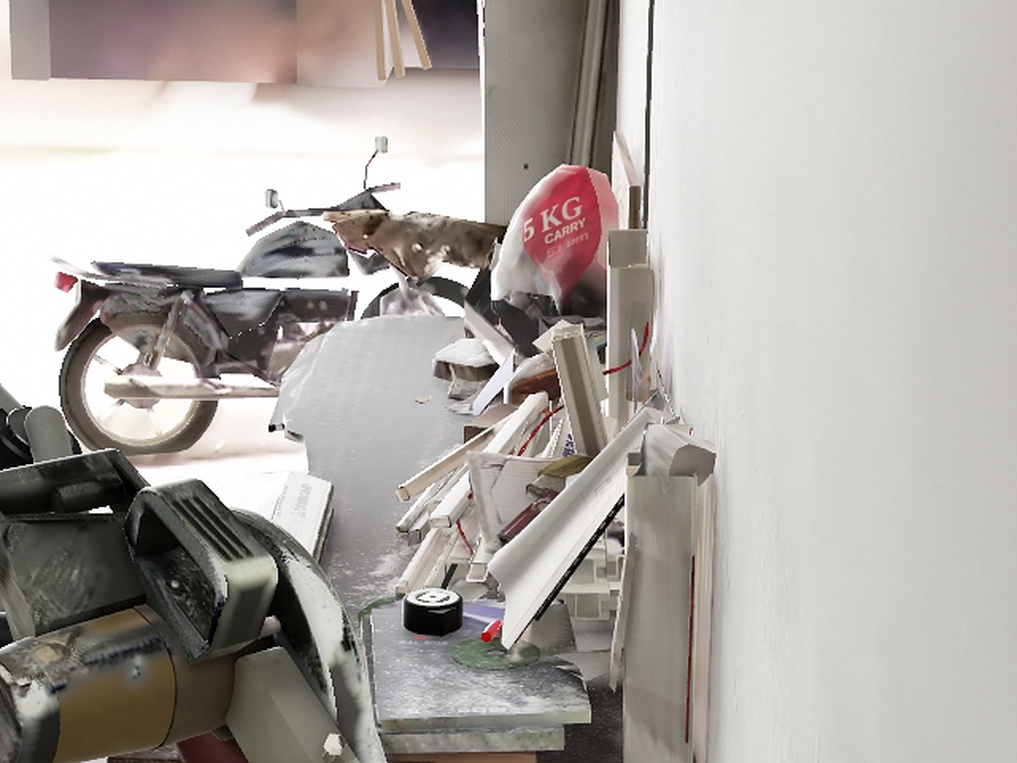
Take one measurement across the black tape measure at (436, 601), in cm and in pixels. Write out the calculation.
True span ≈ 5.9 cm
Edges: (402, 607), (462, 597)
Span in pixels = √((462 - 402)² + (607 - 597)²) = 61 px
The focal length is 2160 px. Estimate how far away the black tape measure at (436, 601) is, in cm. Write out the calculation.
Distance = focal length · true span / span in pixels = 2160 · 5.9 / 61 = 208.9 cm
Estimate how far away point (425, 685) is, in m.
1.93
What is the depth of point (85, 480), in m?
1.60
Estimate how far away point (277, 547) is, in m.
1.55
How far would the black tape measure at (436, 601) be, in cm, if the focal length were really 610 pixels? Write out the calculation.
Distance = focal length · true span / span in pixels = 610 · 5.9 / 61 = 59.0 cm
